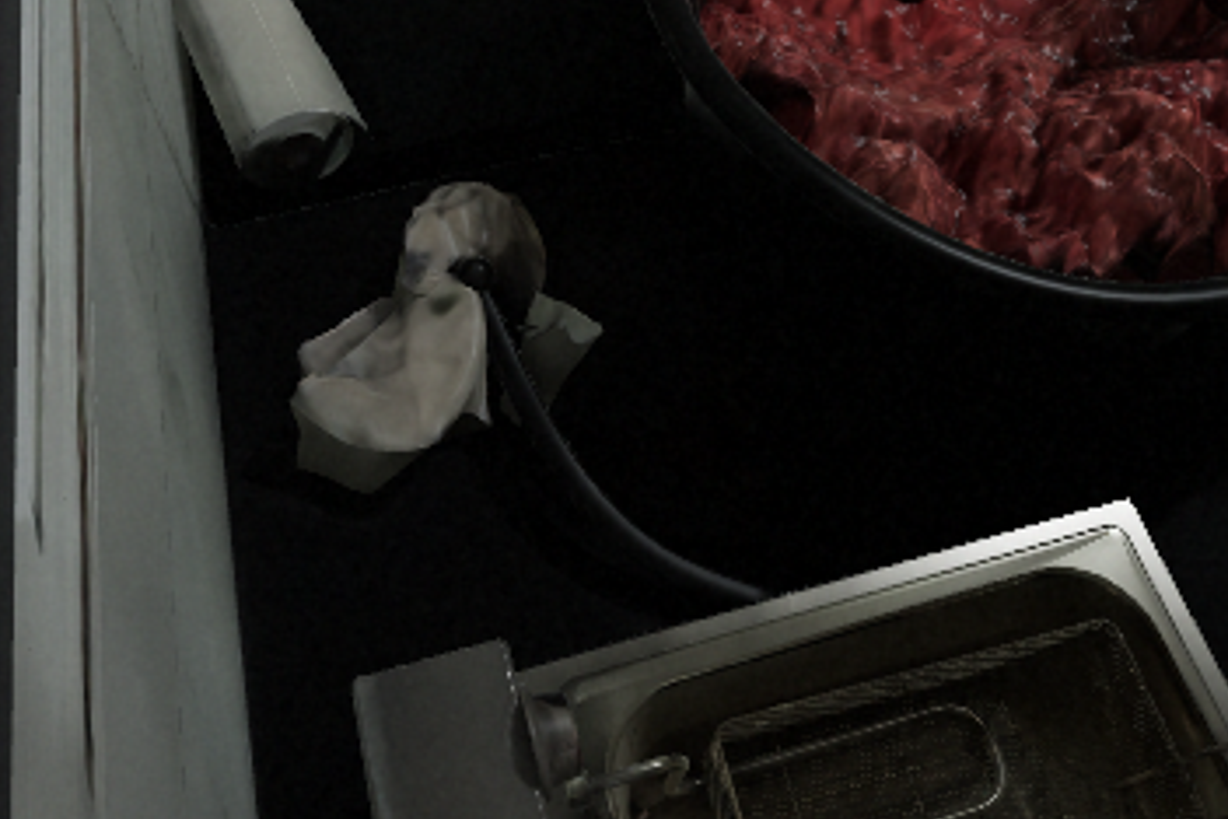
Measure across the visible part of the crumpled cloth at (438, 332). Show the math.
Actual size ≈ 23.4 cm
Edge pixels: (318, 475), (533, 220)
Size in pixels = √((533 − 318)² + (475 − 220)²) = 334 px
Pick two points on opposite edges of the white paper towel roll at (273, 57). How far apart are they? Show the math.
Actual size ≈ 9.2 cm
Edge pixels: (207, 91), (314, 37)
Size in pixels = √((314 − 207)² + (91 − 37)²) = 120 px
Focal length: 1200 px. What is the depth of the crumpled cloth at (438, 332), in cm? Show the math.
Distance = focal length × actual size ÷ size in pixels = 1200 × 23.4 ÷ 334 = 84.1 cm
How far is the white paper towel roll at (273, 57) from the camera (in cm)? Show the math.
Distance = focal length × actual size ÷ size in pixels = 1200 × 9.2 ÷ 120 = 92.0 cm
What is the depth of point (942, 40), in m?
0.860
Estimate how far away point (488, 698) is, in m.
0.500
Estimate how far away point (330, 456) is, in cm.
79.7
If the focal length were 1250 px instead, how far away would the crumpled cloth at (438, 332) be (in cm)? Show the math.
Distance = focal length × actual size ÷ size in pixels = 1250 × 23.4 ÷ 334 = 87.6 cm
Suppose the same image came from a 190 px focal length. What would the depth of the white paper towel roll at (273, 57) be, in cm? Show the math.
Distance = focal length × actual size ÷ size in pixels = 190 × 9.2 ÷ 120 = 14.6 cm
